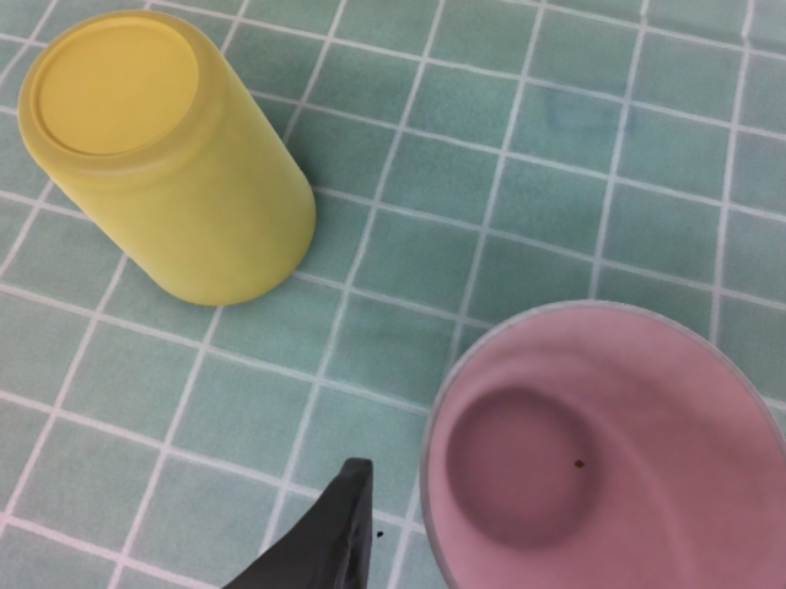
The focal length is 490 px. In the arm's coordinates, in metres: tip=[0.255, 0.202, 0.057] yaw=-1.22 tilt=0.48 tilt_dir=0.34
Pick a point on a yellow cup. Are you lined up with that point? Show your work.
Yellow cup: at (109, 97)
Going straight down, the gripper lands at: (530, 477)
Gap right in the picture ≈ -0.122 m
Gap up in the picture ≈ 0.098 m
Picture right, in the arm's axes = (cos(yaw), sin(yaw)) = (cos(-1.22), sin(-1.22)) = (0.344, -0.939)
Picture up, in the arm's axes = (-sin(yaw), cos(yaw)) = (0.939, 0.344)
Move = gap right × picture right + gap up × picture up = -0.122 × (0.344, -0.939) + 0.098 × (0.939, 0.344) = (0.050, 0.148) m
Goal = tip + move = (0.255, 0.202) + (0.050, 0.148) = (0.305, 0.350) m
Length of the move = √(0.050² + 0.148²) = 0.156 m
Lined up (within 0.02 m)? 0.156 ≥ 0.02, so no
